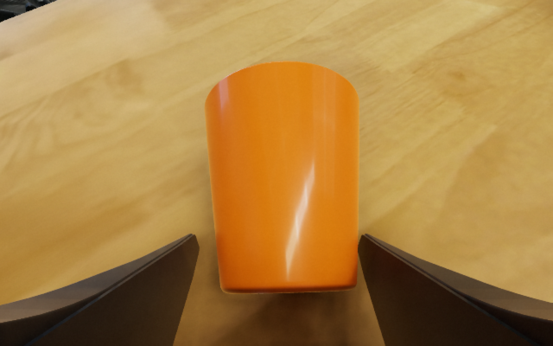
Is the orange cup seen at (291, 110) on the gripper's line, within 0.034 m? No.
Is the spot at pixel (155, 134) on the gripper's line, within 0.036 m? No.
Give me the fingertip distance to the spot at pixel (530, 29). The fingertips are 26.1 cm from the spot at pixel (530, 29).
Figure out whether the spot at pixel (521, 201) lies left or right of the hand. Right, no doubt.
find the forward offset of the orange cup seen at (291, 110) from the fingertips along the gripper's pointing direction The orange cup seen at (291, 110): 1.8 cm.
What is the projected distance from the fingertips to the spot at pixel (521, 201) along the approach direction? Around 2.8 cm forward.
